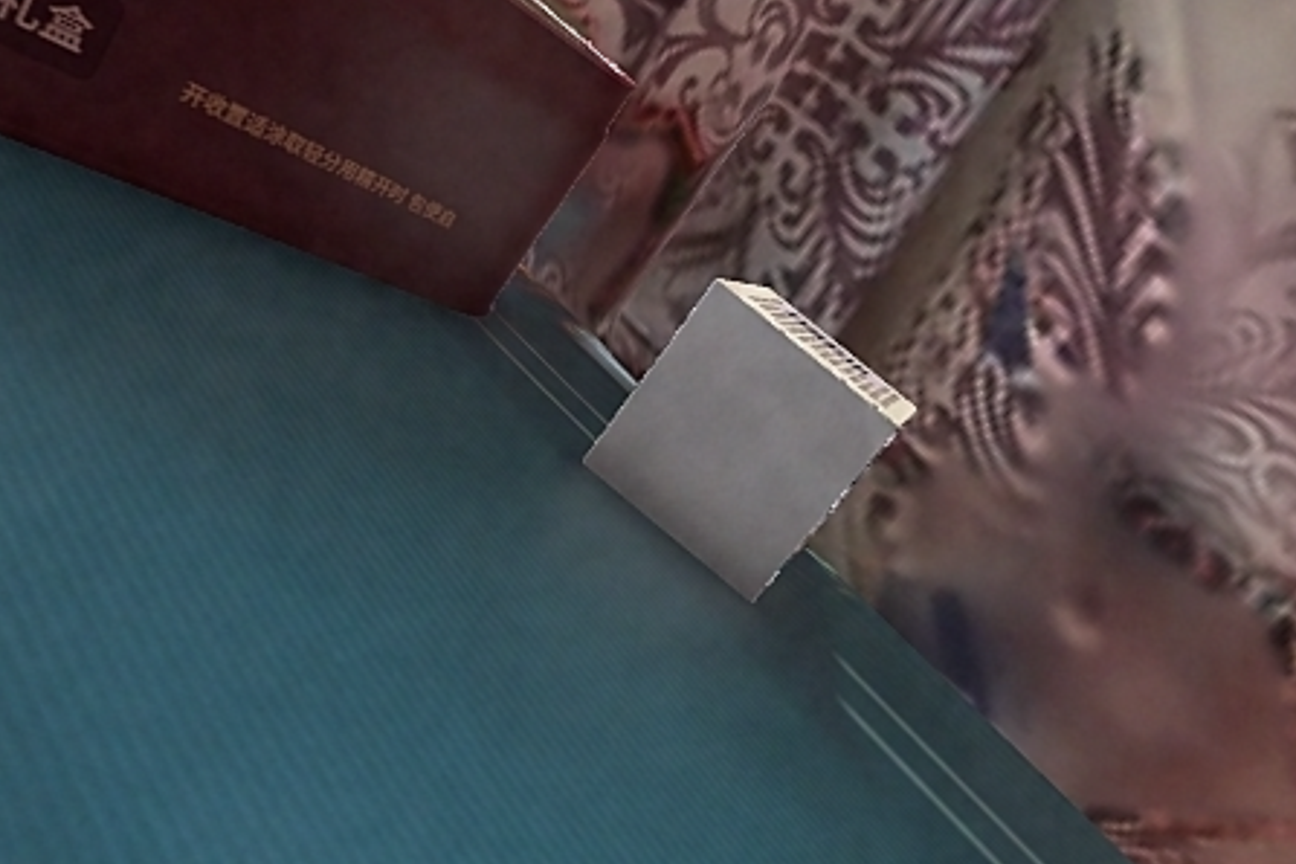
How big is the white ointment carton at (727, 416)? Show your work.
True span ≈ 4.4 cm
Opposite edges: (658, 359), (836, 507)
Span in the image = √((836 - 658)² + (507 - 359)²) = 231 px
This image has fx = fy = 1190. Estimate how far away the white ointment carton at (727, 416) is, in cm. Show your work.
Depth = focal length · true span / span in the image = 1190 · 4.4 / 231 = 22.7 cm
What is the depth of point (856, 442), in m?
0.22
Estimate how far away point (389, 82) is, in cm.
21.5
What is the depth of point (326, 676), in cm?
12.5
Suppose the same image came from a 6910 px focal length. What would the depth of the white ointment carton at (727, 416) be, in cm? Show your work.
Depth = focal length · true span / span in the image = 6910 · 4.4 / 231 = 131.6 cm
